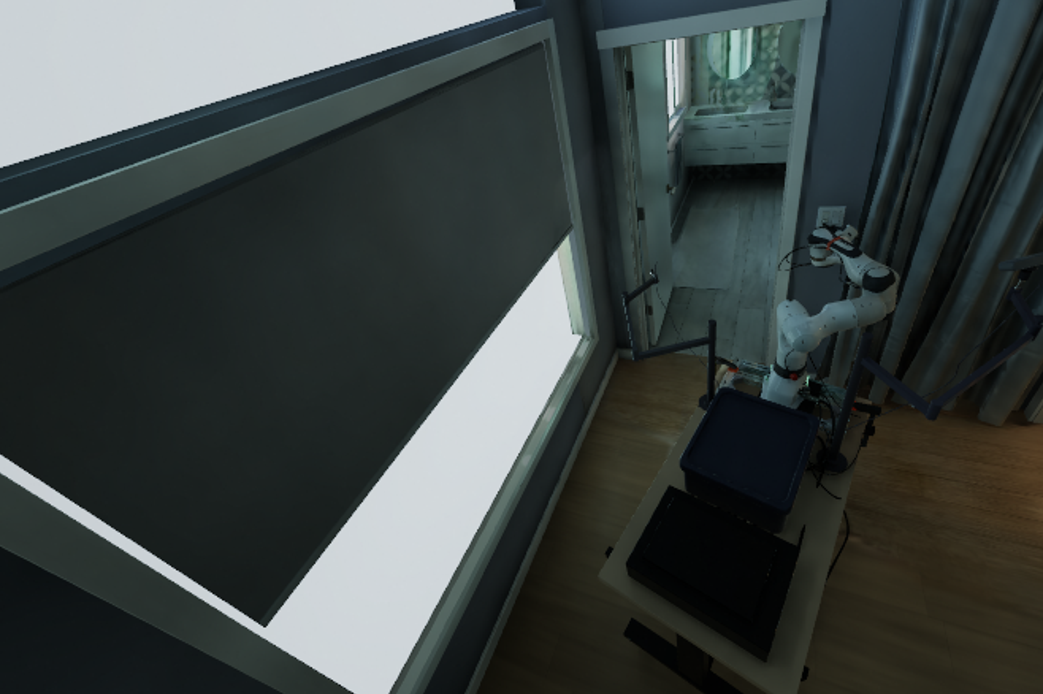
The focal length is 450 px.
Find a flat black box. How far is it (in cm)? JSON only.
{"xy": [698, 536], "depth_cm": 143.8}
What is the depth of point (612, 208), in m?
2.675
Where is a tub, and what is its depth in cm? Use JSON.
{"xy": [720, 465], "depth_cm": 157.0}
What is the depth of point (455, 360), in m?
1.536
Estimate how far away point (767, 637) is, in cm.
121.4
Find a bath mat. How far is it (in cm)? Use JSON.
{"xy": [698, 270], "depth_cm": 409.5}
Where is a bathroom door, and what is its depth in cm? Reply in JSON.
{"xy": [650, 205], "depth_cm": 290.8}
